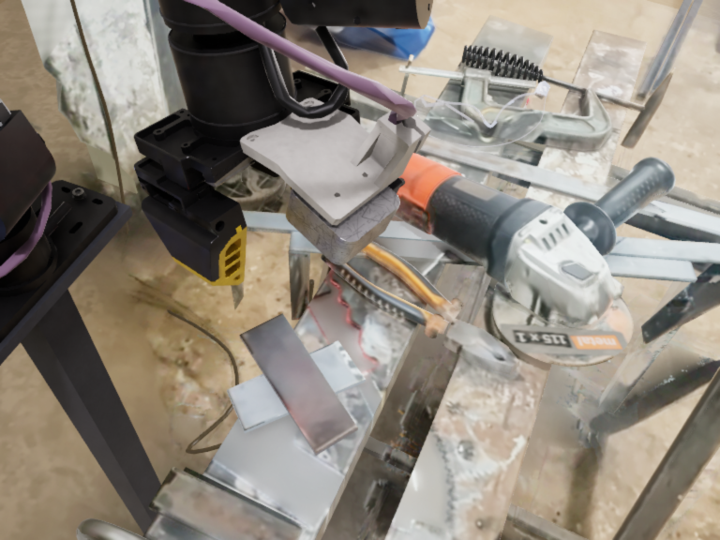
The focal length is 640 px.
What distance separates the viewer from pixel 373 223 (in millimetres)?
305

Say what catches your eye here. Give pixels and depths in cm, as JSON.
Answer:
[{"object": "clear safety glasses", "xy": [507, 122], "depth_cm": 69.4}, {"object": "orange handled pliers", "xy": [487, 352], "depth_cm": 54.0}, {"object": "long gray flat bar", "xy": [595, 190], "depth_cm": 68.6}]

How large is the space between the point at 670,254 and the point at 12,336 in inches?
23.69

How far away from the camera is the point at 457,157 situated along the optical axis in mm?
703

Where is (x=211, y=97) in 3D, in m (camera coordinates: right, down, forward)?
(-0.072, -0.083, 0.309)

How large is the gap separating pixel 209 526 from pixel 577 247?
347 millimetres

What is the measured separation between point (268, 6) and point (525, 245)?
0.290 m

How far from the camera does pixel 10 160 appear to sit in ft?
1.442

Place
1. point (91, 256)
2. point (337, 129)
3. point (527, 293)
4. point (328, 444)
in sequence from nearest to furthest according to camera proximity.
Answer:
1. point (337, 129)
2. point (328, 444)
3. point (527, 293)
4. point (91, 256)

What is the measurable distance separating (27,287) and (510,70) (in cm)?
59.2

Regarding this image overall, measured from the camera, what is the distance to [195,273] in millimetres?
361

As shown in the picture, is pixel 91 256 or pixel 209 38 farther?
pixel 91 256

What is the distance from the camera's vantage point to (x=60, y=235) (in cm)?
56.6

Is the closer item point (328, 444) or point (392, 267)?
point (328, 444)

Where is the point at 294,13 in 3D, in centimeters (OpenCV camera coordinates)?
(-2.8, -10.9, 27.4)

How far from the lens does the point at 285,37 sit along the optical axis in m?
0.315

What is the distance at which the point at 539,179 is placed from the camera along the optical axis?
2.265 ft

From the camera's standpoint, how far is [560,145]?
732mm
